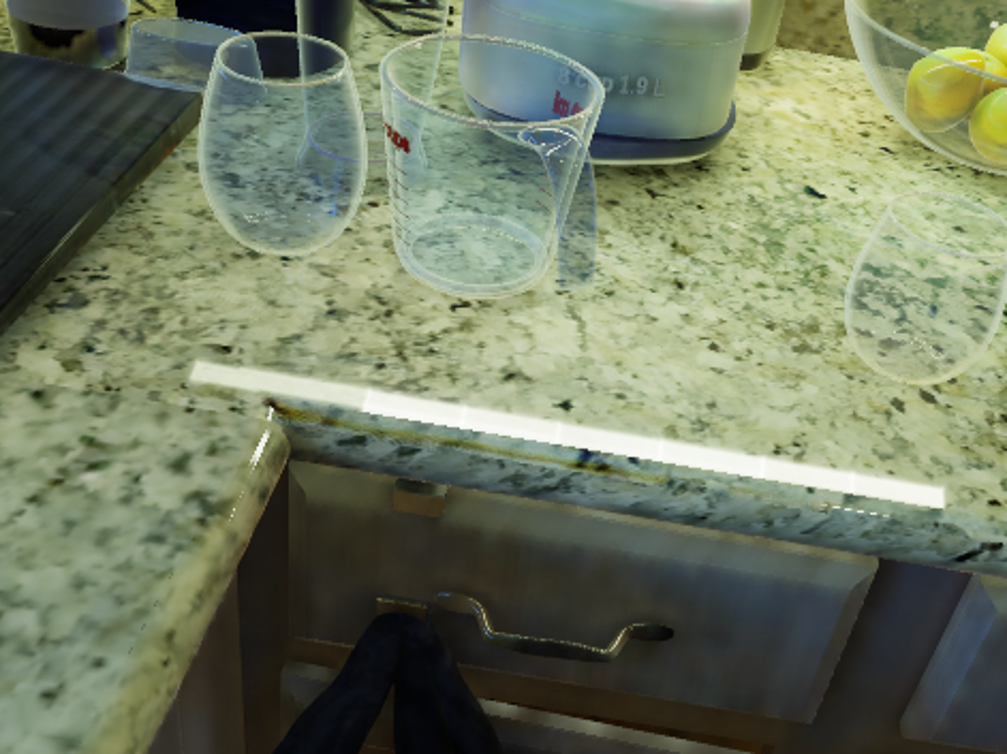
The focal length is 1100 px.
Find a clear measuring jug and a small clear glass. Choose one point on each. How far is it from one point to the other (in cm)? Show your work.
Clear measuring jug: at (529, 129), depth ≈ 53.7 cm
Small clear glass: at (911, 270), depth ≈ 56.1 cm
Offset across the image ≈ 20.4 cm
Depth offset = 56.1 − 53.7 = 2.4 cm
Total distance = √(offset across the image² + depth offset²) = √(20.4² + 2.4²) = 20.5 cm
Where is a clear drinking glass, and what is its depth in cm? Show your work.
Pixel: (287, 122)
Edge pixels: (283, 32), (283, 256)
Size in the image = 256 − 32 = 224 px
Physical size ≈ 12.2 cm
Depth = focal length × physical size / size in the image = 1100 × 12.2 / 224 = 59.9 cm
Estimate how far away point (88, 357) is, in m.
0.519
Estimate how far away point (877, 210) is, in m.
0.783
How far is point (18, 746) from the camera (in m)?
0.355
